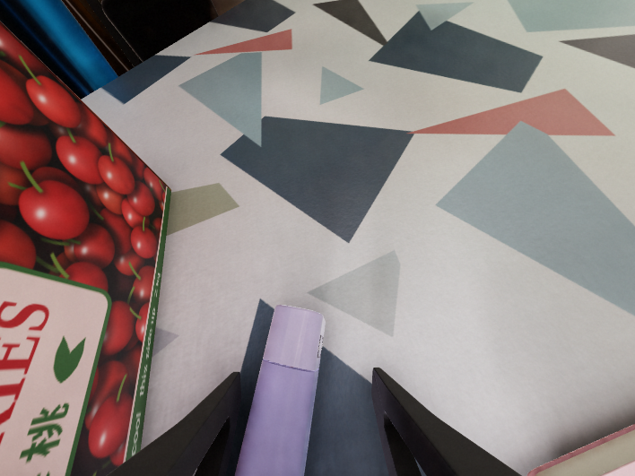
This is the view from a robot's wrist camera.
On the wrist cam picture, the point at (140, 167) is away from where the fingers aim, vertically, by 9.3 cm up.
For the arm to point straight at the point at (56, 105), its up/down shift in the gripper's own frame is 11.8 cm up.
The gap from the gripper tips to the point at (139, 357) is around 8.4 cm.
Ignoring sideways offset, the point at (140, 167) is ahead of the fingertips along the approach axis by 6.9 cm.
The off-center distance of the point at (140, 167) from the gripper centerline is 10.7 cm left.
